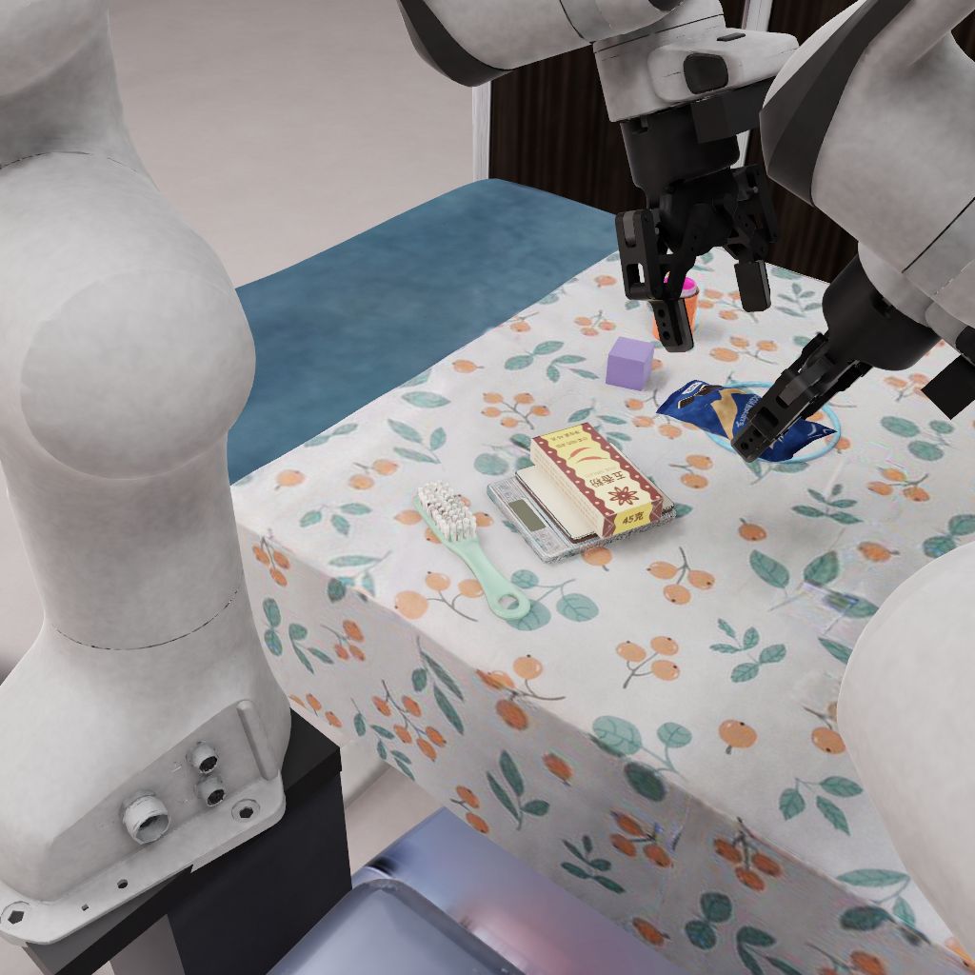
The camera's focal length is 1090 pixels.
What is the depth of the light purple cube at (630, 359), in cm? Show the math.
Physical size ≈ 5.0 cm
Endpoints: (624, 387), (635, 339)
Apparent size = √((635 - 624)² + (387 - 339)²) = 49 px
Depth = focal length · physical size / apparent size = 1090 · 5.0 / 49 = 111.2 cm
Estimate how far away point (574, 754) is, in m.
0.754
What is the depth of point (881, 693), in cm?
28.9
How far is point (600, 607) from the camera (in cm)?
82.7
